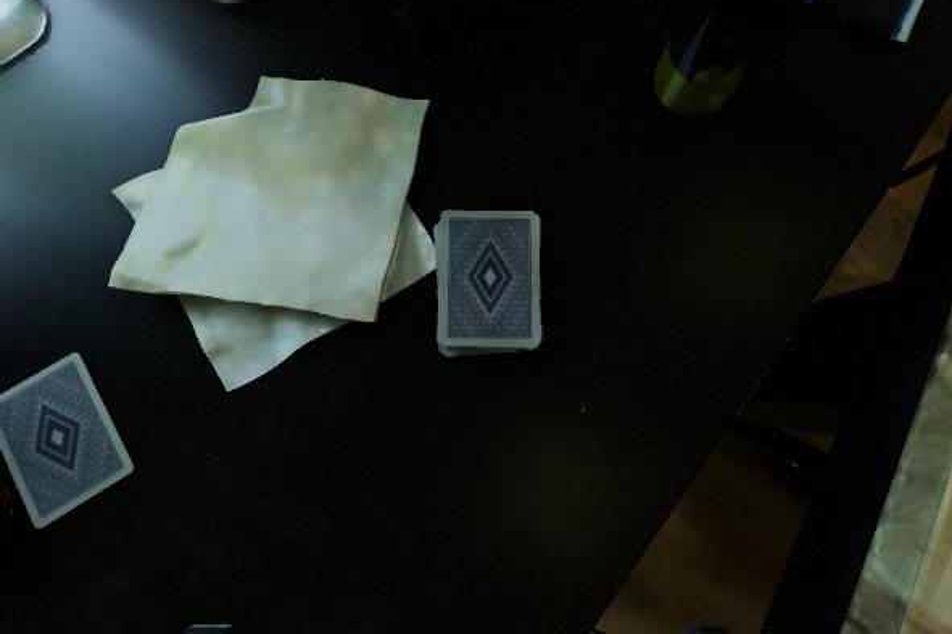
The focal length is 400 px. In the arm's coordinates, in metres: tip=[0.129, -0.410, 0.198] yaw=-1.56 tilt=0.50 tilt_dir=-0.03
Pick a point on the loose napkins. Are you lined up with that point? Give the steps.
Loose napkins: pixel (271, 201)
Where the gripper would land: (493, 455)
Offset right in the image: about -0.145 m
Offset up in the image: about 0.162 m
Image right, in the arm's axes = (cos(yaw), sin(yaw)) = (cos(-1.56), sin(-1.56)) = (0.011, -1.000)
Image up, in the arm's axes = (-sin(yaw), cos(yaw)) = (1.000, 0.011)
Move = offset right * image right + offset up * image up = -0.145 * (0.011, -1.000) + 0.162 * (1.000, 0.011) = (0.160, 0.147) m
Goal = tip + move = (0.129, -0.410) + (0.160, 0.147) = (0.289, -0.263) m
Length of the move = sqrt(0.160^2 + 0.147^2) = 0.217 m
Lined up (within 0.02 m)? 0.217 >= 0.02, so no
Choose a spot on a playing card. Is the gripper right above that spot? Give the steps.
Playing card: pixel (68, 467)
Where the gripper would land: (493, 455)
Offset right in the image: about -0.261 m
Offset up in the image: about -0.005 m
Image right, in the arm's axes = (cos(yaw), sin(yaw)) = (cos(-1.56), sin(-1.56)) = (0.011, -1.000)
Image up, in the arm's axes = (-sin(yaw), cos(yaw)) = (1.000, 0.011)
Move = offset right * image right + offset up * image up = -0.261 * (0.011, -1.000) + (-0.005) * (1.000, 0.011) = (-0.008, 0.261) m
Goal = tip + move = (0.129, -0.410) + (-0.008, 0.261) = (0.121, -0.149) m
Length of the move = sqrt((-0.008)^2 + 0.261^2) = 0.261 m
Lined up (within 0.02 m)? 0.261 >= 0.02, so no
